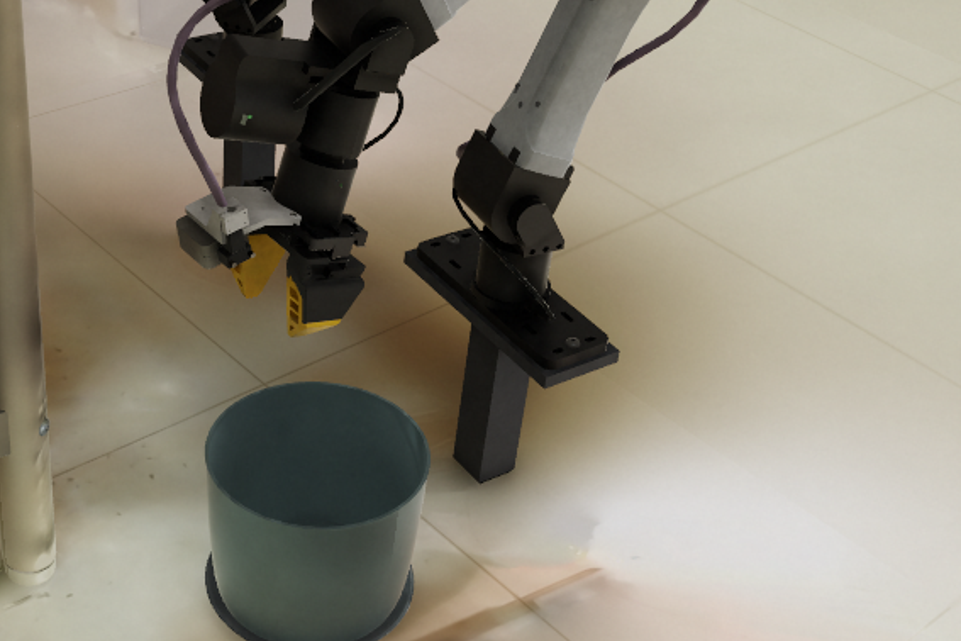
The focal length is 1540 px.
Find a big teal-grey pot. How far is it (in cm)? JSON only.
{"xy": [327, 550], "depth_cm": 115.7}
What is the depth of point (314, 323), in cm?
117.2
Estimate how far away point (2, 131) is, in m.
1.033
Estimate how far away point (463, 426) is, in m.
1.431
